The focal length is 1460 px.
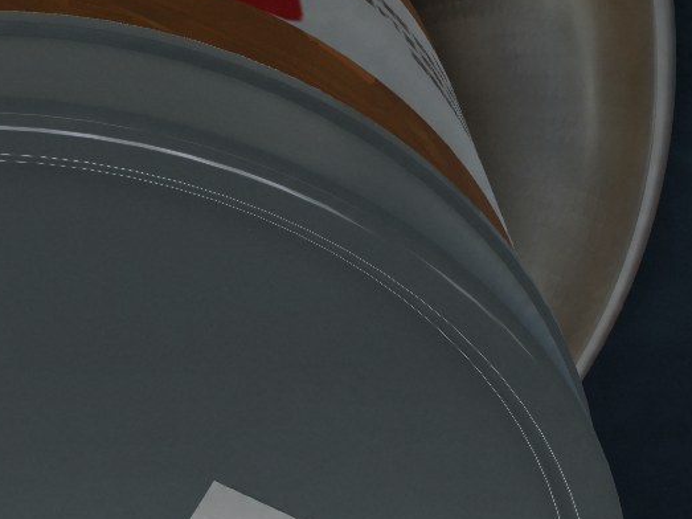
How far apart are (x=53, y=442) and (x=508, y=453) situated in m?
0.03

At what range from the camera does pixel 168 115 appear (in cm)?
7.9

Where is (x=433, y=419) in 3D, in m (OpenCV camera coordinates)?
(0.005, 0.010, 0.090)

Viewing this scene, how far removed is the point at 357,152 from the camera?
0.287 feet

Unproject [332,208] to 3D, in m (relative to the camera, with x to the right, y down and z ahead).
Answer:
(-0.001, -0.003, 0.080)

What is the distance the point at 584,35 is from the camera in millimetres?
148

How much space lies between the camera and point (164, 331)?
3.36 inches

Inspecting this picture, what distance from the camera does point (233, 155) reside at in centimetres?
7.9

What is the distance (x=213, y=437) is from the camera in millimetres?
90

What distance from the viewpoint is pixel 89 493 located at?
9.1 cm

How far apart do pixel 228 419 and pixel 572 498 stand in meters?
0.02

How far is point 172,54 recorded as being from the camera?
0.283 ft

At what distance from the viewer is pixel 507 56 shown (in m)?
0.15

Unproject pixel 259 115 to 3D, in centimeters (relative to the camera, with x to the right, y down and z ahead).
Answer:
(-0.5, -0.8, 8.4)
